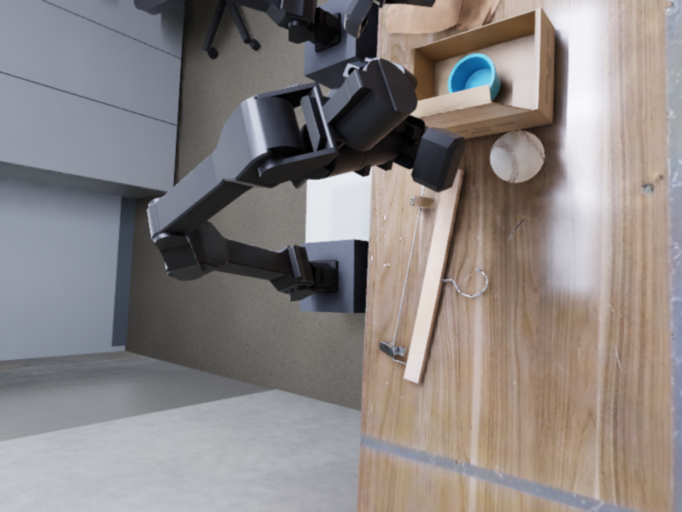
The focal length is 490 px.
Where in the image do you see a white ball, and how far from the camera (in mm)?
(511, 164), 667 mm

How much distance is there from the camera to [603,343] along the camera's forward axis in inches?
25.31

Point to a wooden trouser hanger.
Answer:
[432, 294]

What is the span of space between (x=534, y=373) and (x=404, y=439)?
0.838 feet

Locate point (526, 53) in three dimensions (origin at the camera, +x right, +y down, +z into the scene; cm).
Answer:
(27.8, -30.4, 73.2)

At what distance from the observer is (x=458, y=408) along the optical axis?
76.6 cm

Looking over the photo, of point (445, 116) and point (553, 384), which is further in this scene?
point (553, 384)

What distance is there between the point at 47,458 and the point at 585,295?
139.2 cm

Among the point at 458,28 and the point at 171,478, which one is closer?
the point at 458,28

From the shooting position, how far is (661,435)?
59.6cm

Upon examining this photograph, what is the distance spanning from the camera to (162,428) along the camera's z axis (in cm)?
161.5

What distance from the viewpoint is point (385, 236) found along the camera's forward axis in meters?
0.877

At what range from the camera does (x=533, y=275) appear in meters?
0.706

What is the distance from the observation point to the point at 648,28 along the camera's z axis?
0.633 metres

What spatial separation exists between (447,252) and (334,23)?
517 millimetres

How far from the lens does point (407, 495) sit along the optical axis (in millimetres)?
815

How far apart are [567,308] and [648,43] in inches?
14.20

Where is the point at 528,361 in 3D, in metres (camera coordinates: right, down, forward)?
(0.271, 0.152, 0.703)

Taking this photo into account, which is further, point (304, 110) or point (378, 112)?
point (304, 110)
